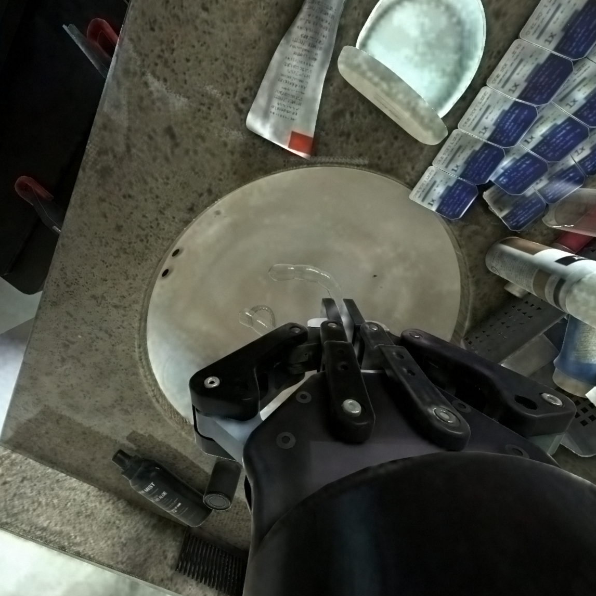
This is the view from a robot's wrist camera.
Need depth of the blue white packets at (515, 79) from the camera. In inches, please.
From where the picture was taken, the blue white packets at (515, 79) is about 7.0 in away.
Need depth of the white oval case at (401, 76) from the camera. In inches, please.
From where the picture was taken, the white oval case at (401, 76) is about 7.2 in away.
Need depth of the toothpaste tube at (279, 121) from the camera. In inches, please.
From where the picture was taken, the toothpaste tube at (279, 121) is about 7.5 in away.
Need depth of the black comb at (203, 535) from the camera. In inches, please.
From where the picture was taken, the black comb at (203, 535) is about 19.0 in away.
Need depth of the white capped bottle at (542, 280) from the camera. In inches, please.
From where the picture was taken, the white capped bottle at (542, 280) is about 7.2 in away.
Need depth of the spot at pixel (232, 476) from the camera. In inches, please.
From where the picture was taken, the spot at pixel (232, 476) is about 15.0 in away.
Which sits closer to the camera, the spot at pixel (355, 297) or the spot at pixel (524, 545), in this frame?
Of the spot at pixel (355, 297) and the spot at pixel (524, 545), the lower depth value goes to the spot at pixel (524, 545).
Judge whether the spot at pixel (41, 589) lies more than 6 in away from the camera. Reply YES or NO.
YES
